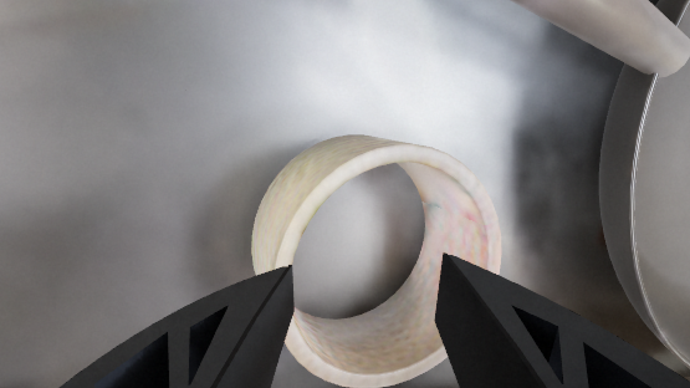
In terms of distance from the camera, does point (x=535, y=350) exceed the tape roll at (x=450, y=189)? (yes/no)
No.
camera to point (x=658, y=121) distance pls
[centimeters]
25.3 centimeters.
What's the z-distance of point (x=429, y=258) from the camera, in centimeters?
22.2 centimeters.
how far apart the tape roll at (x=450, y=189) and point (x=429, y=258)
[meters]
0.045 meters.
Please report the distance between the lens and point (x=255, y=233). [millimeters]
194 millimeters.
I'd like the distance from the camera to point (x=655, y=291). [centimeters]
27.1 centimeters.
